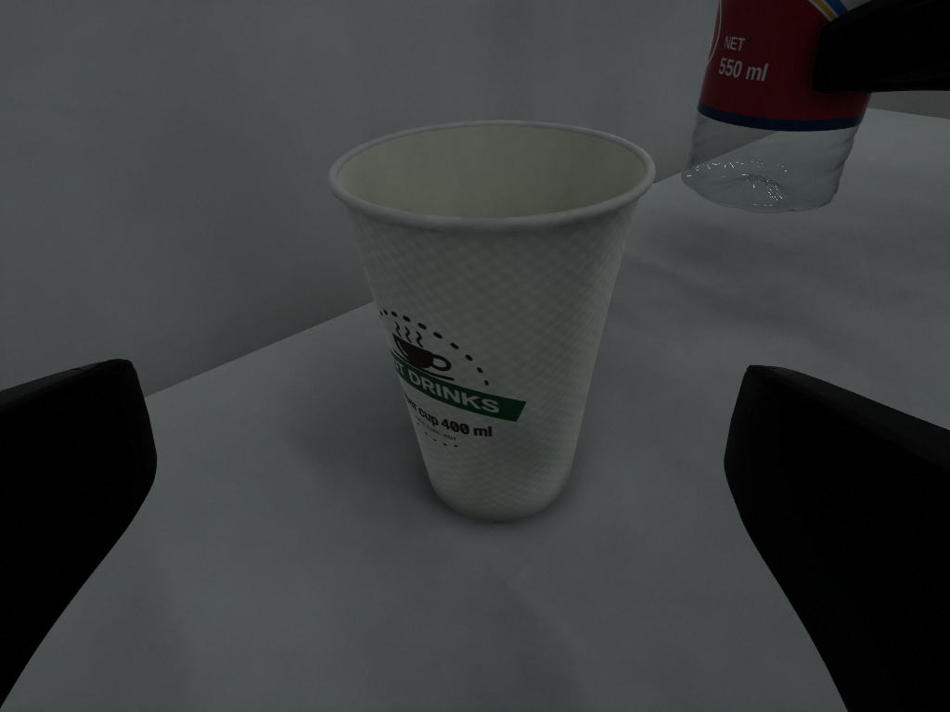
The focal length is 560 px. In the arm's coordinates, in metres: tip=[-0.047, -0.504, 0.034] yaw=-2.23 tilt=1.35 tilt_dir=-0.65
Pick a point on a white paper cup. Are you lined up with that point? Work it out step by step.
White paper cup: pixel (468, 345)
Spot straight below the gripper: (472, 685)
Offset right in the picture: about 0.004 m
Offset up in the picture: about 0.047 m
Picture right, in the arm's axes = (cos(yaw), sin(yaw)) = (cos(-2.23), sin(-2.23)) = (-0.612, -0.790)
Picture up, in the arm's axes = (-sin(yaw), cos(yaw)) = (0.790, -0.612)
Move = offset right * picture right + offset up * picture up = 0.004 * (-0.612, -0.790) + 0.047 * (0.790, -0.612) = (0.035, -0.032) m
Target = tip + move = (-0.047, -0.504) + (0.035, -0.032) = (-0.012, -0.536) m
Distance to move = sqrt(0.035^2 + (-0.032)^2) = 0.047 m
Lined up (within 0.02 m)? 0.047 >= 0.02, so no
